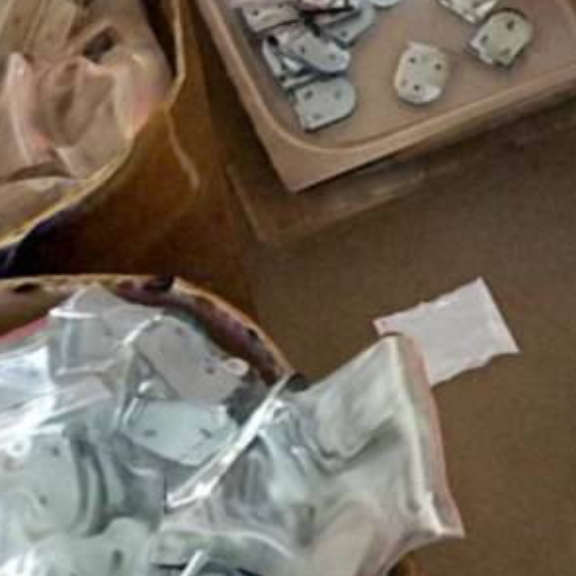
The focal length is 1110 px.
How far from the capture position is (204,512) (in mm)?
375

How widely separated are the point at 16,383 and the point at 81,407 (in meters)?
0.027

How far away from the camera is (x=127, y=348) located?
1.327 ft

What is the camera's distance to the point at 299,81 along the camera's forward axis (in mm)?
736

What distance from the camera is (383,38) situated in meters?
0.754

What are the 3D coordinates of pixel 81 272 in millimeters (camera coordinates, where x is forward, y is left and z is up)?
(498, 93, 7)

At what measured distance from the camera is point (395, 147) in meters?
0.645

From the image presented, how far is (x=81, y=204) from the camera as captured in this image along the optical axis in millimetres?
449

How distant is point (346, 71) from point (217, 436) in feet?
1.324

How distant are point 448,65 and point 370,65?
0.052m

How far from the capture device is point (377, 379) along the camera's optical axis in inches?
14.84

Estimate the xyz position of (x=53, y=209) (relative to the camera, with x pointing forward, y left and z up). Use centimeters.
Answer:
(44.2, 9.3, 3.1)

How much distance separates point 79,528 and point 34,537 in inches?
0.61

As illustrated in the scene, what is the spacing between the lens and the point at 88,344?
0.410 meters

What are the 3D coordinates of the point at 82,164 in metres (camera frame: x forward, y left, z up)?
(0.537, 0.099, 0.059)

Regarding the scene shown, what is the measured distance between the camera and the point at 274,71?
0.738 meters
